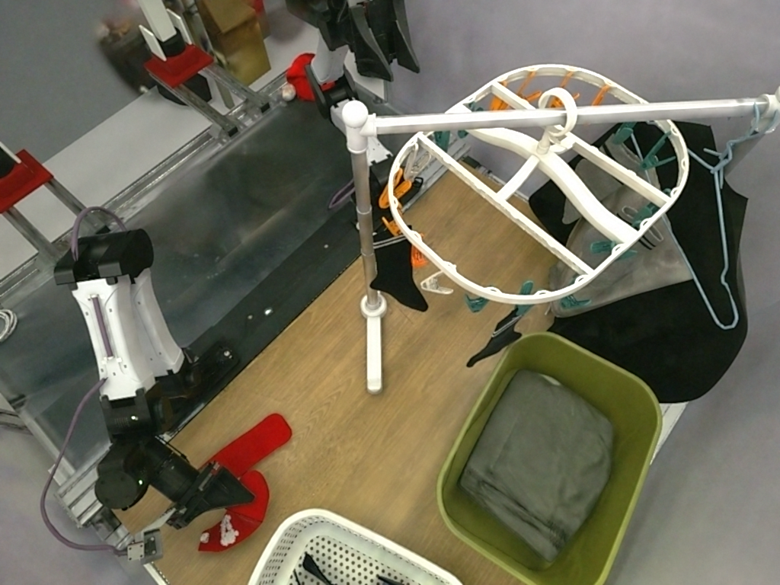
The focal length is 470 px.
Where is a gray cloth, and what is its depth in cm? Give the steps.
Location: (561, 452)
Endpoints: (502, 525), (579, 396)
Span in pixels = sqrt((579 - 502)**2 + (525 - 396)**2) = 150 px
True span ~ 27.1 cm
Distance = focal length * true span / span in pixels = 470 * 27.1 / 150 = 84.9 cm
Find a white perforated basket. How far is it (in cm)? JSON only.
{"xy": [423, 579], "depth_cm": 83.0}
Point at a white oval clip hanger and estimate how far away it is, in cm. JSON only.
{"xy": [592, 213], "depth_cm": 60.9}
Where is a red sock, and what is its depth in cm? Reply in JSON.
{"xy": [243, 520], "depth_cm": 82.3}
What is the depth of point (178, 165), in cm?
125.1
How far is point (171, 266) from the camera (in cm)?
110.9
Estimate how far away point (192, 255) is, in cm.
112.2
